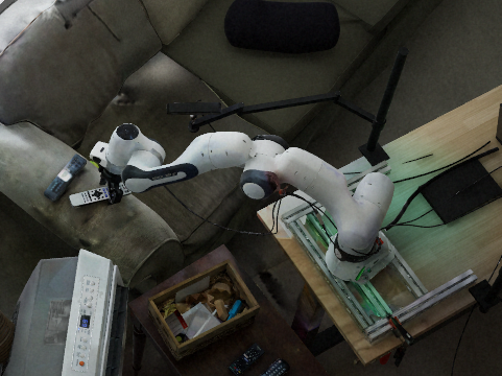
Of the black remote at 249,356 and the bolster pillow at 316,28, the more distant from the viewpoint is the bolster pillow.
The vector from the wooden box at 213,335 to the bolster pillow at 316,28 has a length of 4.3 ft.
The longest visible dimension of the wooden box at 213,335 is 1.0 ft.
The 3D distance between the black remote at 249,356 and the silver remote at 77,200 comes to 2.5 ft.
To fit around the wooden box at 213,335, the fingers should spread 0.7 ft.
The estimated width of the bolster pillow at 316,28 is 0.6 ft.
